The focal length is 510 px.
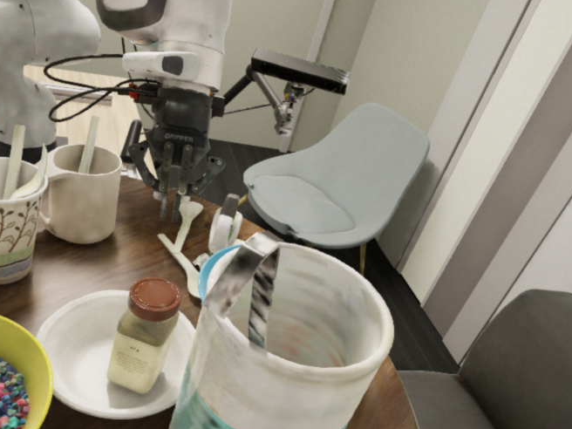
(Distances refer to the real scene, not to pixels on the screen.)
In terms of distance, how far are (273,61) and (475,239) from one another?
64.59 inches

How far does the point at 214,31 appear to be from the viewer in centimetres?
65.3

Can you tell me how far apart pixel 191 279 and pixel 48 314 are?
166 millimetres

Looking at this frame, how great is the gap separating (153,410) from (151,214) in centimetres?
36.0

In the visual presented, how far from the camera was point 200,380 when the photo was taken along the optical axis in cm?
33.4

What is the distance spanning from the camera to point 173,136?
0.68 m

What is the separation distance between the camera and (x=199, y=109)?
0.66m

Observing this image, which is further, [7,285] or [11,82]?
[11,82]

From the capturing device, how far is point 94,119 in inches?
24.57

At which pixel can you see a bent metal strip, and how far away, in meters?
[264, 255], 0.221 meters

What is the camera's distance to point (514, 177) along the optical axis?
6.845ft

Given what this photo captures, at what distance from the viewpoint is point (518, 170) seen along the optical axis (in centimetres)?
207.0

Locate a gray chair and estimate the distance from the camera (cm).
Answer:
(363, 161), 259.7 cm

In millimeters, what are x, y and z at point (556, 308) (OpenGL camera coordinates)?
(767, -266, -1459)

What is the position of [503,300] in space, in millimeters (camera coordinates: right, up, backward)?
(873, -346, -2062)

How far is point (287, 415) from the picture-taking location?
30.7cm

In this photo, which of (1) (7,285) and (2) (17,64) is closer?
(1) (7,285)

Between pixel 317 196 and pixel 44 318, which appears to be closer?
pixel 44 318

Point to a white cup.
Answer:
(95, 197)

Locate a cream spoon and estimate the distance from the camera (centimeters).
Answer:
[185, 208], 74.3 centimeters

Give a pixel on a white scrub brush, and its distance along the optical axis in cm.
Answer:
(225, 236), 64.1 cm

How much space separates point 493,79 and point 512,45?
15.1cm
